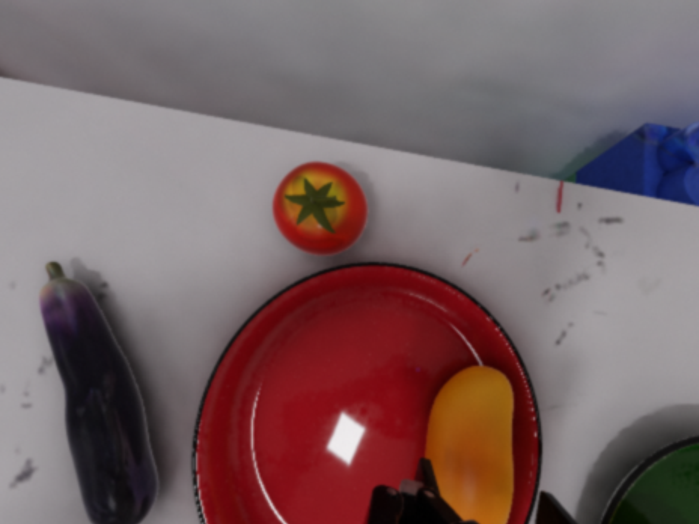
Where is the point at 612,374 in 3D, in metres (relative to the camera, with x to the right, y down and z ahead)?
(0.229, 0.097, 0.218)

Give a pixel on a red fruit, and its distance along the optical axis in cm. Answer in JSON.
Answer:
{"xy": [309, 207], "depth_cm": 21.6}

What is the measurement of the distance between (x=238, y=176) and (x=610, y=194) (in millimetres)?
355

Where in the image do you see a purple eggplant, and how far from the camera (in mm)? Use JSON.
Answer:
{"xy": [130, 496], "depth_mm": 227}

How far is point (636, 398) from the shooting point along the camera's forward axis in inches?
8.36

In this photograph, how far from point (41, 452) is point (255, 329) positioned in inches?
7.41

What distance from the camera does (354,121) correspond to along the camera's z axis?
0.65 m

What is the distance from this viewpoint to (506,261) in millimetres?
244

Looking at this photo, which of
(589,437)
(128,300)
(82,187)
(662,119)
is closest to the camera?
(589,437)

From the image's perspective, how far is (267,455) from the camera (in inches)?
9.73

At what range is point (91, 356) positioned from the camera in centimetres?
25.2

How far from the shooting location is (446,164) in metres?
0.26

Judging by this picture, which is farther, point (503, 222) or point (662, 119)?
point (662, 119)

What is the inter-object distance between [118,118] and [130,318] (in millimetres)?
190

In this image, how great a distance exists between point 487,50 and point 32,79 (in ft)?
3.55

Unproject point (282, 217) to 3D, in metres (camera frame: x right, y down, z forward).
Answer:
(-0.044, -0.033, 0.225)

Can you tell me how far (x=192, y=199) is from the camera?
0.958ft

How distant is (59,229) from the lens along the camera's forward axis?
30.4 centimetres

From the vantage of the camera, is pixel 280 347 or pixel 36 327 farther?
pixel 36 327
